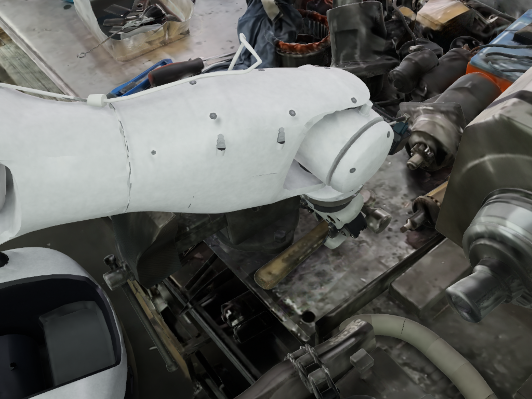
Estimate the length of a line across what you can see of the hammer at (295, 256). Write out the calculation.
Actual span ~ 2.7 cm
Edge pixels: (287, 247), (300, 263)
Span in the image = sqrt((300 - 287)**2 + (263 - 247)**2) = 21 px
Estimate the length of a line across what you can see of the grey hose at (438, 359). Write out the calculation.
Actual span ~ 15.1 cm
Edge pixels: (357, 315), (488, 386)
Span in the image = sqrt((488 - 357)**2 + (386 - 315)**2) = 149 px
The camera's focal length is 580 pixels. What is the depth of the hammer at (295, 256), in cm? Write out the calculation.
Distance from the camera = focal length * actual span / span in the image = 580 * 2.7 / 21 = 74.6 cm
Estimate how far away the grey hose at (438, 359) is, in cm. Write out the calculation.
Distance from the camera = focal length * actual span / span in the image = 580 * 15.1 / 149 = 58.8 cm
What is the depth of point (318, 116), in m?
0.445
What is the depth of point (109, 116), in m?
0.390
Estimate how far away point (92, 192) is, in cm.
38.1
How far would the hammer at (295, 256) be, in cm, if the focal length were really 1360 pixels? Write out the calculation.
Distance from the camera = focal length * actual span / span in the image = 1360 * 2.7 / 21 = 174.9 cm
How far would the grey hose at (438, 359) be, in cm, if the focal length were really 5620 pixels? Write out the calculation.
Distance from the camera = focal length * actual span / span in the image = 5620 * 15.1 / 149 = 569.5 cm
